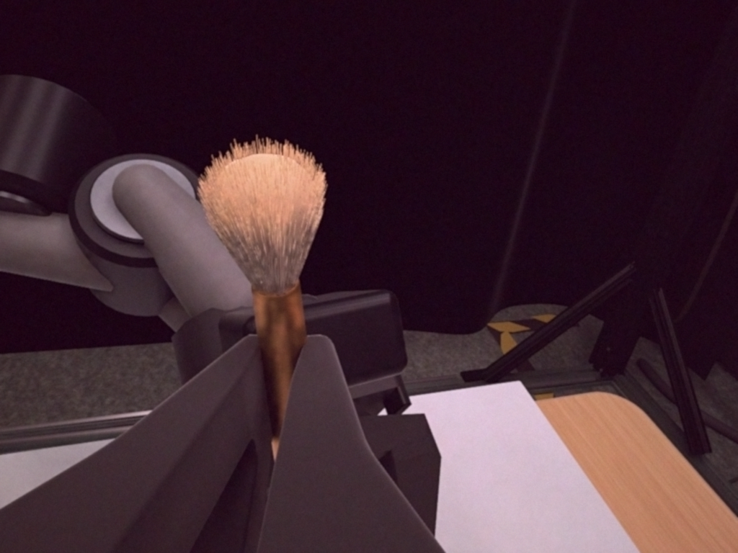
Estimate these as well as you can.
What depth does the camera see pixel x=543, y=489 at? roughly 15.1 inches
Would pixel x=652, y=86 be more than 100 inches from the camera in this shot? no
How much distance separates the camera from pixel x=419, y=99? roughly 45.5 inches
What distance separates pixel x=566, y=152 from the camera? roughly 54.4 inches
What's the distance from my viewpoint to pixel x=344, y=121? roughly 46.1 inches
For pixel x=456, y=8 and the makeup brush near x=264, y=220, whose distance to the camera is larger? pixel x=456, y=8
